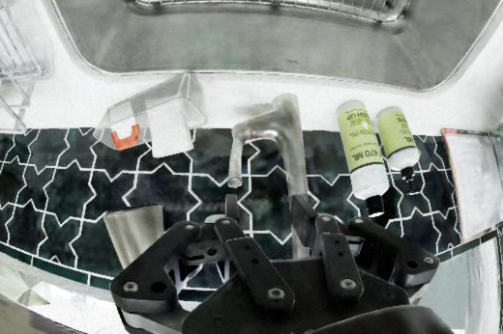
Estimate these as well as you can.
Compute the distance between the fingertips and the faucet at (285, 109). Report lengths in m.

0.241

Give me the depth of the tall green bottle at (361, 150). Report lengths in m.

0.340

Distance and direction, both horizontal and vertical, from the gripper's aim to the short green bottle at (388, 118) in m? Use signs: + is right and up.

[0.294, 0.052]

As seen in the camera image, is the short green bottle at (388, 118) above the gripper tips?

yes

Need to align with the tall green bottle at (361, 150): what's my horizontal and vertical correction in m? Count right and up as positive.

[0.193, 0.002]

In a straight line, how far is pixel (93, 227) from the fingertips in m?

0.364

